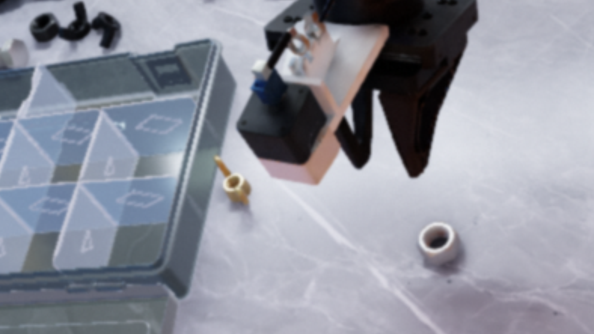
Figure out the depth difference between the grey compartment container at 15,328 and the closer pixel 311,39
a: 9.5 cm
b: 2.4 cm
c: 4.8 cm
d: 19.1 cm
d
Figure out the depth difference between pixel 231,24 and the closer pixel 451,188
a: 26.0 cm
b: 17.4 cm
b
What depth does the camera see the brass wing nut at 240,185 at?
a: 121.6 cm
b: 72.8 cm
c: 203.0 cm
b
